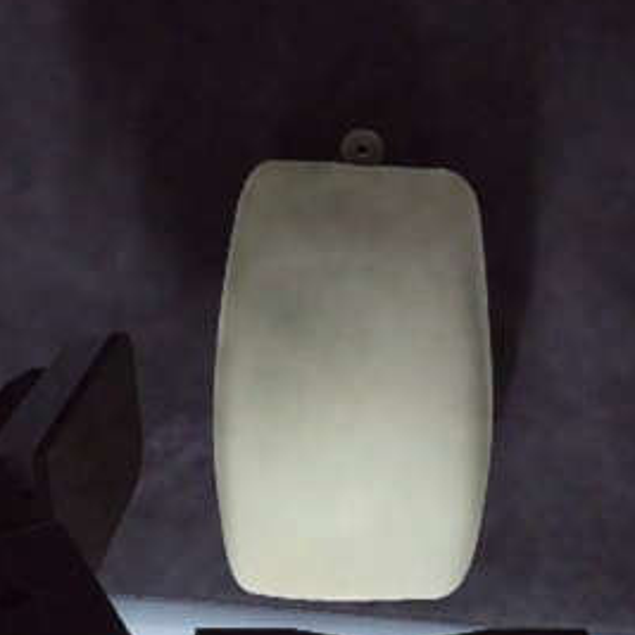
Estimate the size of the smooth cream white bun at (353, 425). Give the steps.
True size ≈ 6.4 cm
Edge pixels: (353, 131), (353, 598)
Size in pixels = 598 − 131 = 467 px
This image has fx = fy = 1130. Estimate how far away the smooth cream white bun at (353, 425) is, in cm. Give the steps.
Distance from the camera = focal length × true size ÷ size in pixels = 1130 × 6.4 ÷ 467 = 15.5 cm
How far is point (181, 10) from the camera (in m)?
0.164
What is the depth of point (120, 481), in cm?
14.5
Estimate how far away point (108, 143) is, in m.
0.171
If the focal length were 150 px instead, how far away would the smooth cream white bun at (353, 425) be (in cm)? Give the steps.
Distance from the camera = focal length × true size ÷ size in pixels = 150 × 6.4 ÷ 467 = 2.1 cm
